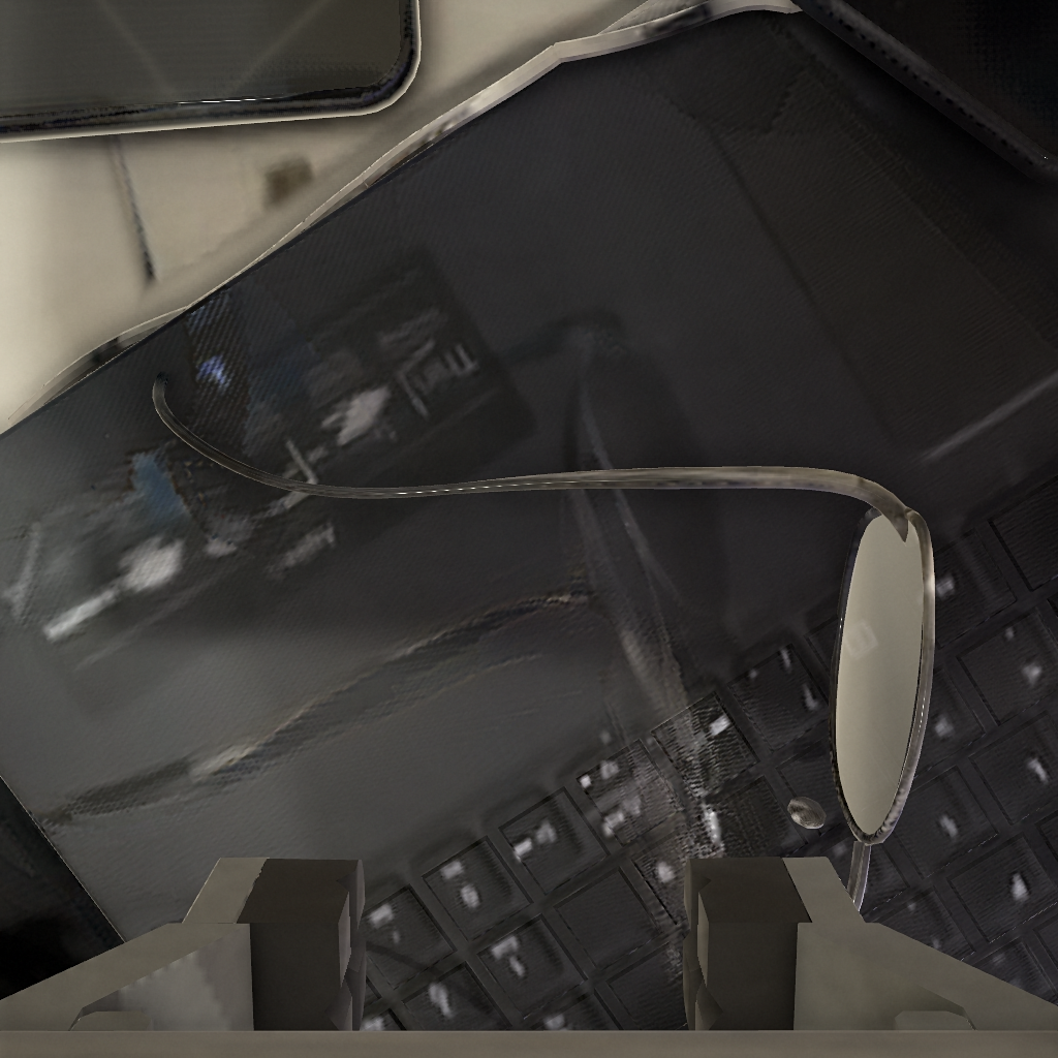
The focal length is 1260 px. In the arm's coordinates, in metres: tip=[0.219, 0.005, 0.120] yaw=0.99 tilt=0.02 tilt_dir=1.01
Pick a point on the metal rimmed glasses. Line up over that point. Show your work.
Metal rimmed glasses: pixel (862, 763)
Going straight down, the gripper lands at: (515, 675)
Error right in the picture ≈ 0.056 m
Error up in the picture ≈ -0.007 m
Picture right, in the arm's axes = (cos(yaw), sin(yaw)) = (cos(0.99), sin(0.99)) = (0.549, 0.836)
Picture up, in the arm's axes = (-sin(yaw), cos(yaw)) = (-0.836, 0.549)
Move = error right * picture right + error up * picture up = 0.056 * (0.549, 0.836) + (-0.007) * (-0.836, 0.549) = (0.037, 0.043) m
New position = tip + move = (0.219, 0.005) + (0.037, 0.043) = (0.256, 0.048) m
Length of the move = sqrt(0.037^2 + 0.043^2) = 0.057 m
Already lined up (within 0.02 m)? 0.057 >= 0.02, so no
